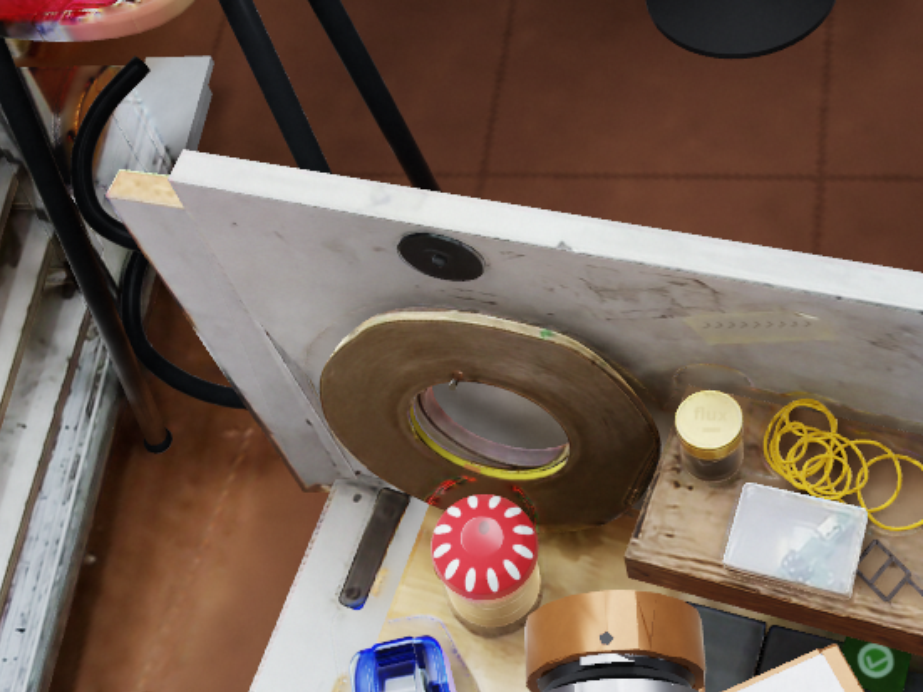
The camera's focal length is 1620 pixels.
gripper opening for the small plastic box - 5.2 centimetres
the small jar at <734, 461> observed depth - 67.8 centimetres
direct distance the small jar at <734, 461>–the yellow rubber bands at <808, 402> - 4.6 centimetres
